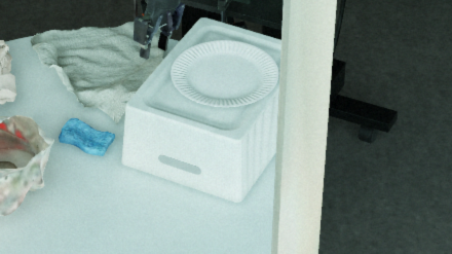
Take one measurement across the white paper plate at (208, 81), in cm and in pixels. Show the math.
Physical span: about 22.9 cm
Opposite edges: (170, 73), (278, 73)
Apparent span = 278 - 170 = 108 px
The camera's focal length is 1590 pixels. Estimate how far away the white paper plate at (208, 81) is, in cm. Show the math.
Distance from the camera = focal length * physical span / apparent span = 1590 * 22.9 / 108 = 337.1 cm
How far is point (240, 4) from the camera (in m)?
3.673
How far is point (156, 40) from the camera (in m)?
3.721
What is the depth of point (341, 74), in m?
4.579
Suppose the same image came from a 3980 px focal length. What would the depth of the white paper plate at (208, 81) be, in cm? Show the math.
Distance from the camera = focal length * physical span / apparent span = 3980 * 22.9 / 108 = 843.9 cm
